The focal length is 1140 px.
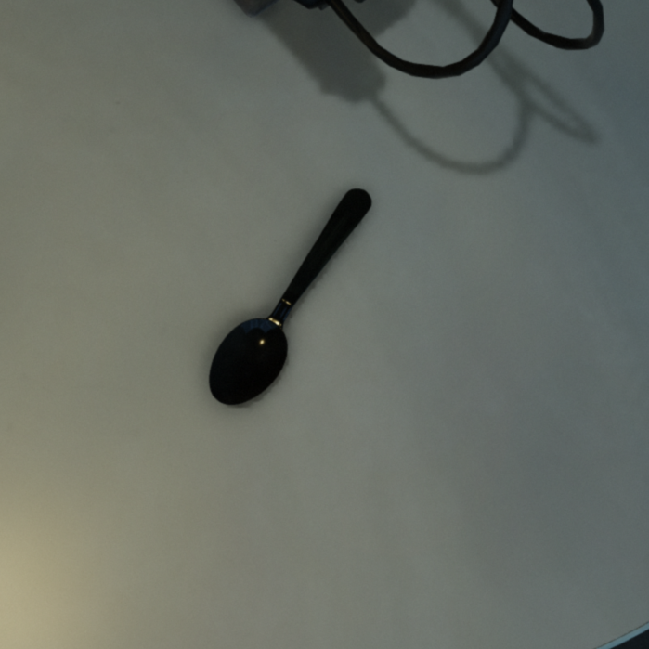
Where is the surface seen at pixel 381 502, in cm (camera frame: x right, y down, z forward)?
(3.2, 10.0, 63.7)

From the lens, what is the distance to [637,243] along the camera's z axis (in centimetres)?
69.9

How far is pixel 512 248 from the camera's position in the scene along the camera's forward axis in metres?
0.686

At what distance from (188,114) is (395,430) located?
22.3cm

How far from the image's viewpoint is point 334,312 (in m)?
0.660

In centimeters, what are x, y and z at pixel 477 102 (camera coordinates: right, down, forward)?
(9.5, -13.8, 70.6)

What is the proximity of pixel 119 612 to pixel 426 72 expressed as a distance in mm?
323

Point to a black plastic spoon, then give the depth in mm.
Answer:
(241, 381), 637 mm

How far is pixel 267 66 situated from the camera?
0.691m

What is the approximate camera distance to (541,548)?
64.4cm

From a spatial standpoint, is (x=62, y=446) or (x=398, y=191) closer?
(x=62, y=446)

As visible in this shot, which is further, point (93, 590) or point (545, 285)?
point (545, 285)

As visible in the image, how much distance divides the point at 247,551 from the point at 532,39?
36.6cm

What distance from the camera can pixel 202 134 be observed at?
0.674 metres

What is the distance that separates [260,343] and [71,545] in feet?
0.495

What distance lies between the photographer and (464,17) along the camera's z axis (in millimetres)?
719

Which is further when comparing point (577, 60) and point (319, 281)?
point (577, 60)

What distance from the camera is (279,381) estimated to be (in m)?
0.645
